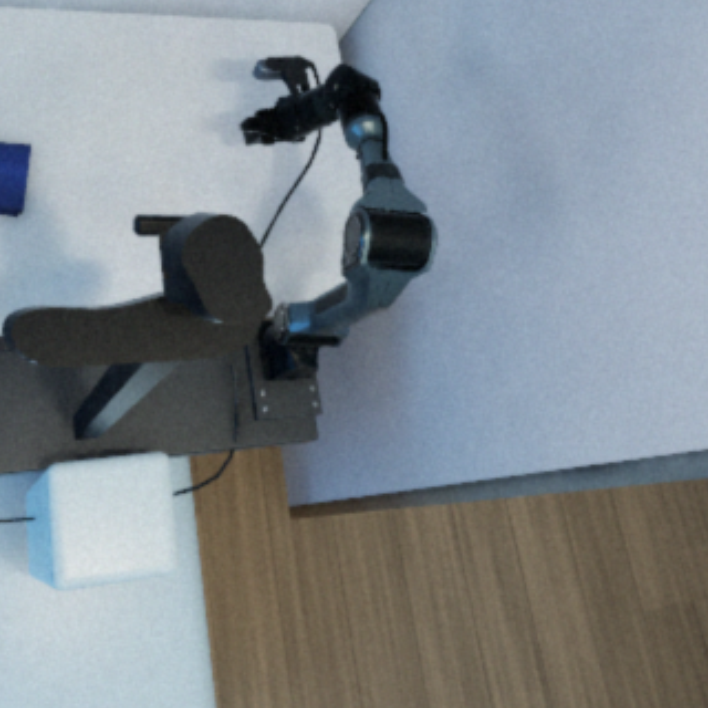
| point 379,658 camera distance | 2.15 meters. |
| closer to viewer point 419,704 vs point 98,501 | Point 98,501. |
| point 450,507 depth | 2.31 meters. |
| camera depth of point 549,268 | 1.20 meters. |
| distance from camera to point 625,445 | 1.12 meters. |
| sensor-to-point 565,470 distance | 1.22 meters. |
